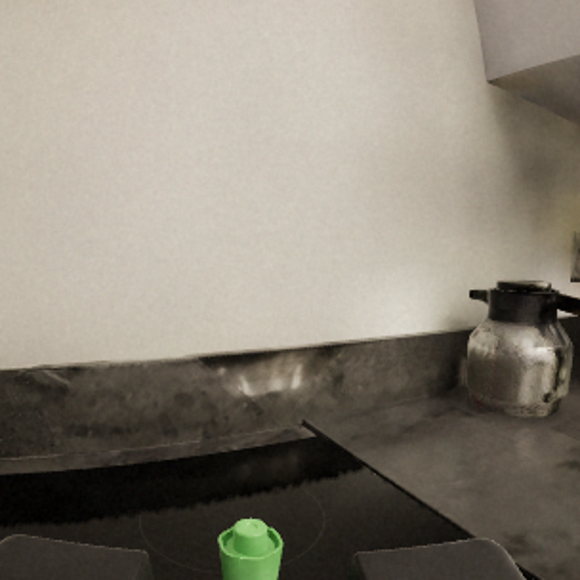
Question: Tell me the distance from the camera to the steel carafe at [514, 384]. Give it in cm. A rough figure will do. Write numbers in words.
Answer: fifty-three centimetres

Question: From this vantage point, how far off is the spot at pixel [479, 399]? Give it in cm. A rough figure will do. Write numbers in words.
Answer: fifty-eight centimetres

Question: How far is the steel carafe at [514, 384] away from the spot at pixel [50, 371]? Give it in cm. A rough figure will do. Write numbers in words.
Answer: fifty-five centimetres

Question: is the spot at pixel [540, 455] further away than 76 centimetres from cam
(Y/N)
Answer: N

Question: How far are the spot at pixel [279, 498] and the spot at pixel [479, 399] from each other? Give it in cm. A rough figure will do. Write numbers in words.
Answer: thirty-five centimetres

